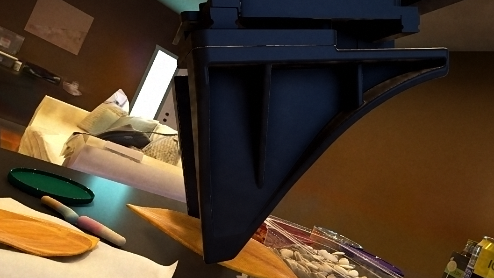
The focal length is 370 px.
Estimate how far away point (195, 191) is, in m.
0.187
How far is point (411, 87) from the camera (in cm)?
14.1
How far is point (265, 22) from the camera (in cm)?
15.6
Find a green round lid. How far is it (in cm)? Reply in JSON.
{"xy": [54, 182], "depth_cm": 42.5}
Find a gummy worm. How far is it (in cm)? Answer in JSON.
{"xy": [112, 237], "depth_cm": 32.5}
